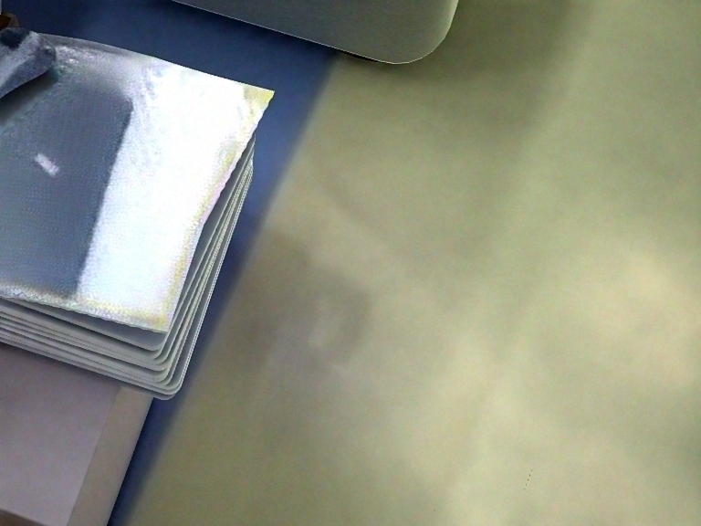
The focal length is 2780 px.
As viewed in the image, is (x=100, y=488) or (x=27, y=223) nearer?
(x=27, y=223)

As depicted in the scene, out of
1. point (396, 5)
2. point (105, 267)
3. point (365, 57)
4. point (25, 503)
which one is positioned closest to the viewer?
point (105, 267)

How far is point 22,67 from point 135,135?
0.386ft

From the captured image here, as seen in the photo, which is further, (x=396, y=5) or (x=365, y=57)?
(x=365, y=57)

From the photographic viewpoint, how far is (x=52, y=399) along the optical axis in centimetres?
263.3

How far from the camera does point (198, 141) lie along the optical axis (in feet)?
8.171

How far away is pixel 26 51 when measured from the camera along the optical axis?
249.2 centimetres

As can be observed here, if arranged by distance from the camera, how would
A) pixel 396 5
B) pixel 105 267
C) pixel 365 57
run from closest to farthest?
pixel 105 267, pixel 396 5, pixel 365 57

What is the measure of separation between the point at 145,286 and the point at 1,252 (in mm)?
131

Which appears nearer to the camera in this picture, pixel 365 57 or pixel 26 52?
pixel 26 52

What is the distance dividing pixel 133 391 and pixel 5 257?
34.5 cm

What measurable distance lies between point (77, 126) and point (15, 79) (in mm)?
68

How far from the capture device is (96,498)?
2.718 m

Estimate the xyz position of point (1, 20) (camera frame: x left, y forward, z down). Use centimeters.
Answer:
(32.8, 261.5, -22.8)

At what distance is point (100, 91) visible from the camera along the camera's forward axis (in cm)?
250.7

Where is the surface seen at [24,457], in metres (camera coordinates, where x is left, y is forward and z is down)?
(0.307, 2.614, 0.182)

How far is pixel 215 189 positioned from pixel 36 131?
16.8 cm

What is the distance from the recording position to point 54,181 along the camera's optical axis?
2461mm

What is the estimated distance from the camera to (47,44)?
250.1 cm

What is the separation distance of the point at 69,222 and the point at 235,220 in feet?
0.890

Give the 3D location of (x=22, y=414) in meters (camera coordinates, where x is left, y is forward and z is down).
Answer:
(0.310, 2.628, 0.143)

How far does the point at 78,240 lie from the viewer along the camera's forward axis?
244.0 centimetres

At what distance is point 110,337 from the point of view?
8.145ft
